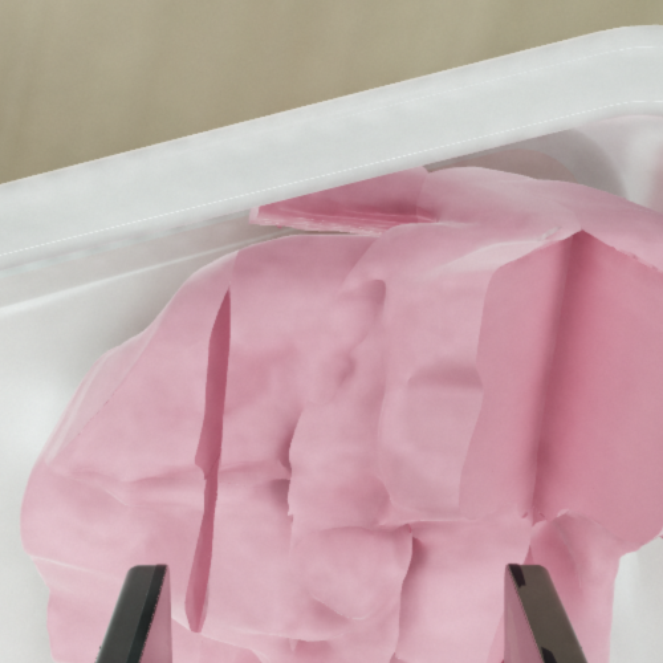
> Is it the case that the surface at (37, 600) is closer to the camera than the surface at (324, 533)?
no
> What's the distance to the surface at (220, 196) from the camera position?
18.8 centimetres
> Could you check if the surface at (432, 419) is closer to the camera than 10 centimetres?
no
> is the camera less than 50 centimetres away from the surface at (117, 126)
yes
> The surface at (31, 312) is less than 70 centimetres from camera, true?
yes
> Is the separation between the surface at (397, 35) and the camera under 40 centimetres?
yes
> Judging from the image, how far is the surface at (432, 419) from the surface at (117, 126)?
12.5 centimetres
